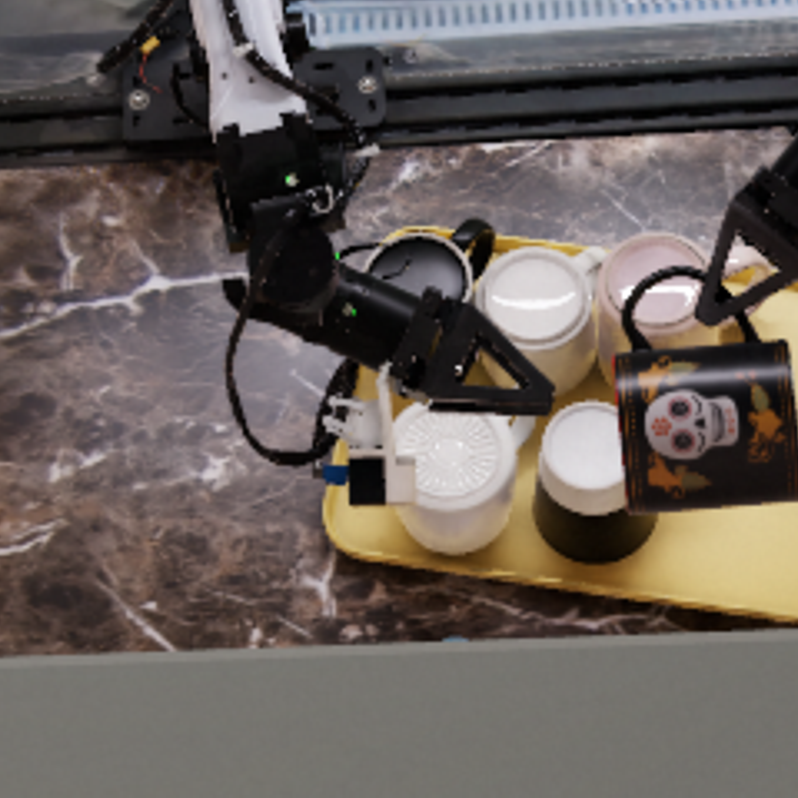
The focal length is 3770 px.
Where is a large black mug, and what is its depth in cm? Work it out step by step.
Position in the image: (736, 413)
Opposite edges: (615, 395), (794, 379)
Size in pixels = √((794 − 615)² + (395 − 379)²) = 180 px
True size ≈ 11.2 cm
Depth = focal length × true size / size in pixels = 3770 × 11.2 / 180 = 234.6 cm
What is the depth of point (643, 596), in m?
2.637
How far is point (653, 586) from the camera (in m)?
2.655
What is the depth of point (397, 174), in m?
2.860
